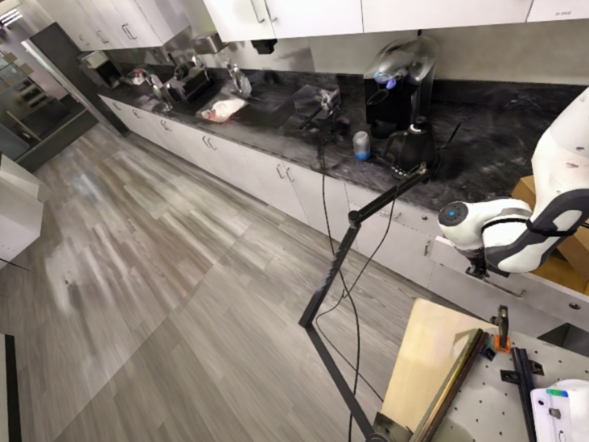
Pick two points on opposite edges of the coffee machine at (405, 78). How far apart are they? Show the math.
Actual size ≈ 28.1 cm
Edges: (364, 72), (432, 83)
Apparent size = √((432 − 364)² + (83 − 72)²) = 69 px
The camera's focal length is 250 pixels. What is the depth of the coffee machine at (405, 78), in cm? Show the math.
Depth = focal length × actual size / apparent size = 250 × 28.1 / 69 = 101.8 cm
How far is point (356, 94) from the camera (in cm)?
149.0
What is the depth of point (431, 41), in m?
1.014
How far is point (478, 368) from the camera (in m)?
0.616
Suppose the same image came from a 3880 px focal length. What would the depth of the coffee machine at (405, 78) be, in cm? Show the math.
Depth = focal length × actual size / apparent size = 3880 × 28.1 / 69 = 1580.1 cm
